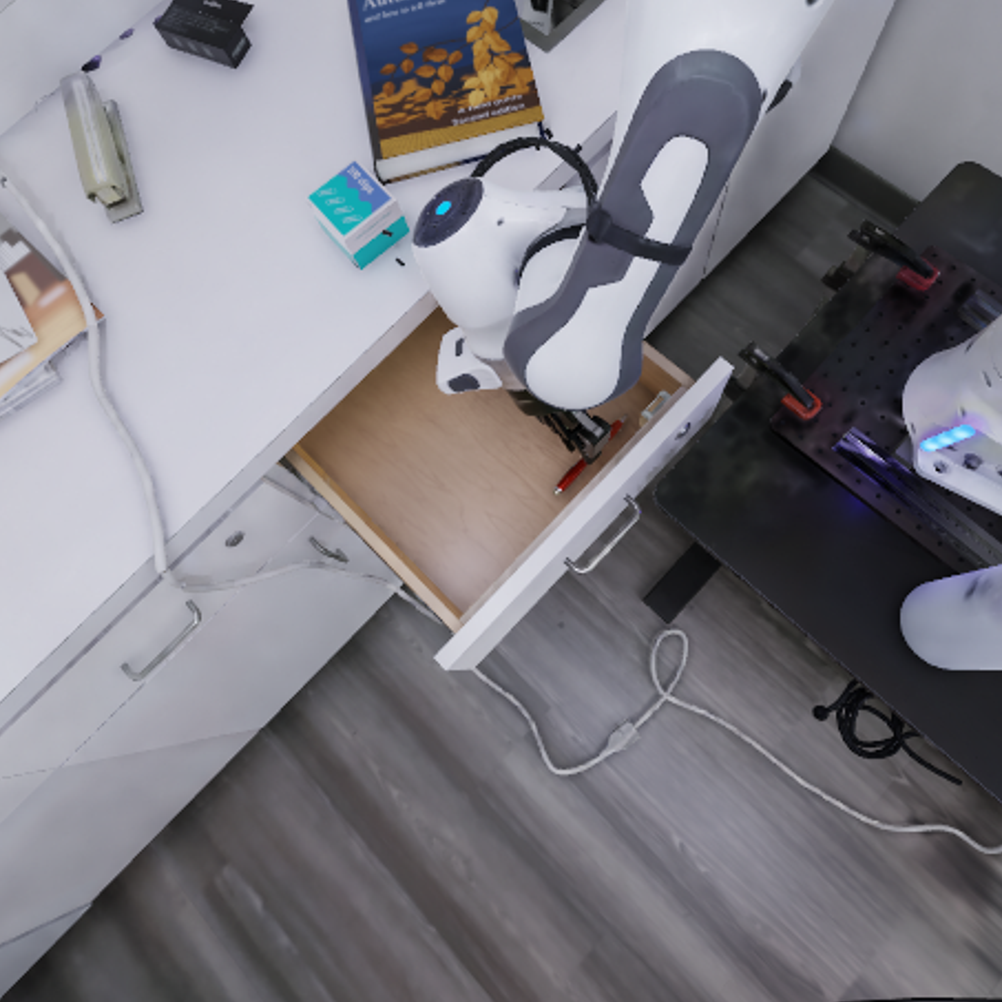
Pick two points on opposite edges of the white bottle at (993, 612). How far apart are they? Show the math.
Physical span ≈ 9.2 cm
Endpoints: (993, 566), (993, 669)
Apparent span = 669 − 566 = 103 px
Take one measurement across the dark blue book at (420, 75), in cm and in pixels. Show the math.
Physical span ≈ 19.1 cm
Endpoints: (360, 90), (526, 49)
Apparent span = √((526 − 360)² + (90 − 49)²) = 171 px
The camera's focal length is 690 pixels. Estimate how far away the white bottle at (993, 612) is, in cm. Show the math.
Distance = focal length × physical span / apparent span = 690 × 9.2 / 103 = 61.6 cm
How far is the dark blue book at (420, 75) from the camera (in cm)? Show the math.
Distance = focal length × physical span / apparent span = 690 × 19.1 / 171 = 77.1 cm
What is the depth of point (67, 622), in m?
0.698
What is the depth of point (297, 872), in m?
1.420
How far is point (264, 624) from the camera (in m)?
1.044
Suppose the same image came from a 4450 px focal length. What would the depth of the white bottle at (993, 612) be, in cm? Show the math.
Distance = focal length × physical span / apparent span = 4450 × 9.2 / 103 = 397.5 cm
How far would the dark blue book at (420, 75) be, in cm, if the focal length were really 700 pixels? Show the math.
Distance = focal length × physical span / apparent span = 700 × 19.1 / 171 = 78.2 cm
